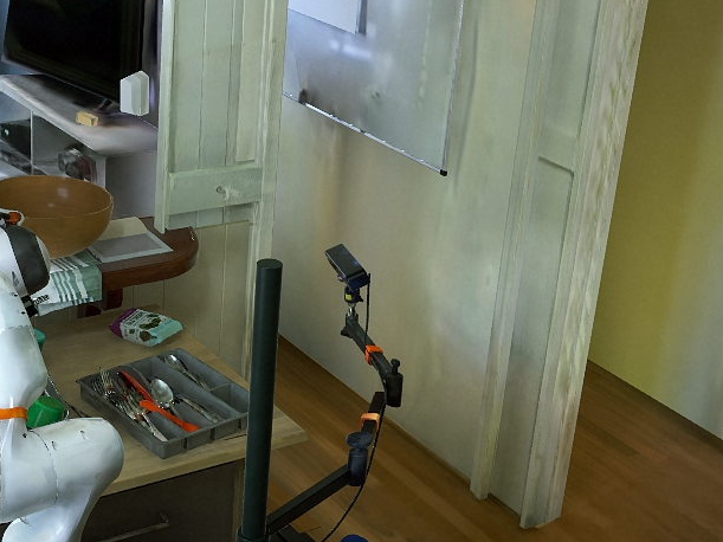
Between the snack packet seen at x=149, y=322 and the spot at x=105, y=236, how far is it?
They're about 0.8 feet apart.
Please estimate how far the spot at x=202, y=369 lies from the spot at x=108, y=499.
Estimated: 1.3 feet.
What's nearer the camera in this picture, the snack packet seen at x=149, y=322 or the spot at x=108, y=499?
Looks like the spot at x=108, y=499.
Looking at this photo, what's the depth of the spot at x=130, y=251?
The camera is 9.8 feet from the spot at x=130, y=251.
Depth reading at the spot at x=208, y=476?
Approximately 8.5 feet.
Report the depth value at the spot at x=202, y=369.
Roughly 9.1 feet from the viewpoint.
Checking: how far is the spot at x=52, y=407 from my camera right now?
That's 7.7 feet.
